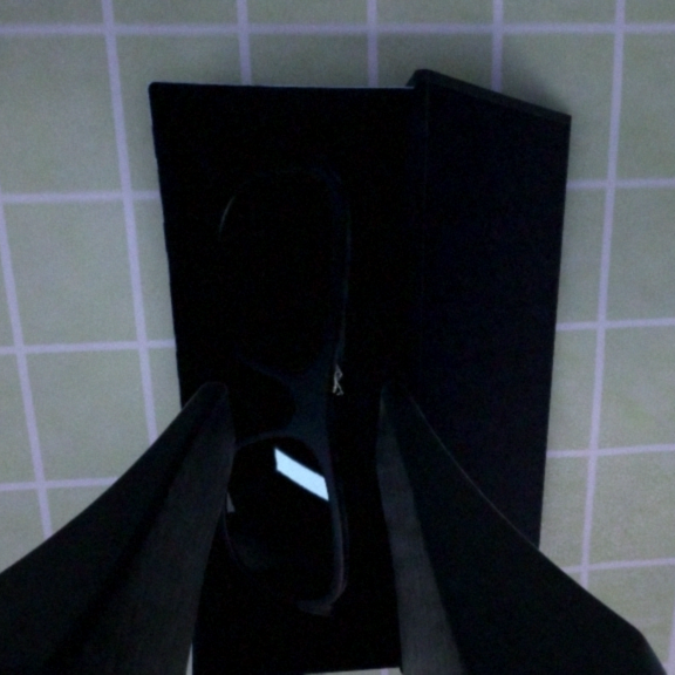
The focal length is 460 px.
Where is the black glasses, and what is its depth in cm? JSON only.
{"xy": [268, 308], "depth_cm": 12.8}
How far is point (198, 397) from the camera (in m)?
0.103
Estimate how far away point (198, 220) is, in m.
0.141
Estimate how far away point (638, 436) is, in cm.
16.8
